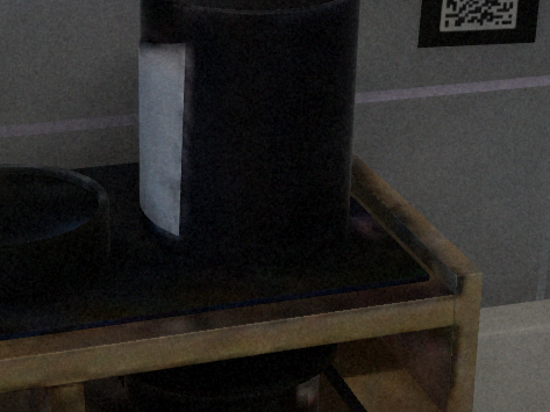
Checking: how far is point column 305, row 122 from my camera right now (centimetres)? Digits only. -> 42.9
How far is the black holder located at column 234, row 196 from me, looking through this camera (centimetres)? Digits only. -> 43.3
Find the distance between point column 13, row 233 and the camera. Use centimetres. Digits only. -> 42.7
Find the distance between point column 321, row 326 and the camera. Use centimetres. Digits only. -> 42.5
